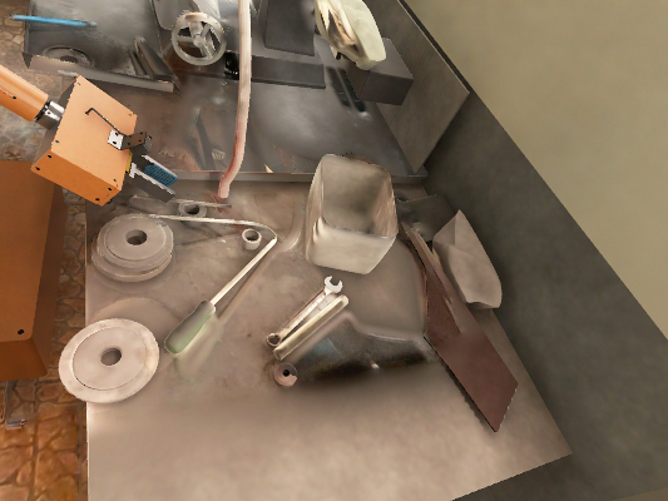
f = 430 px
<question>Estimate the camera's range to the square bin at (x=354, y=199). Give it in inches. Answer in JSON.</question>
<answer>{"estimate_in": 32.3}</answer>
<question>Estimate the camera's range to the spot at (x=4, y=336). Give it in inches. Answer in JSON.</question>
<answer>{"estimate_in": 36.8}</answer>
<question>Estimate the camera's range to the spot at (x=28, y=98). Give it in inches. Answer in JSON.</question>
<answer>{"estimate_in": 20.0}</answer>
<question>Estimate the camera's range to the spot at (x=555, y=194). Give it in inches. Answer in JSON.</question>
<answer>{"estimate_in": 26.1}</answer>
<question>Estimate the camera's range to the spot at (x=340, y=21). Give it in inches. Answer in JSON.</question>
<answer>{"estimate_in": 30.7}</answer>
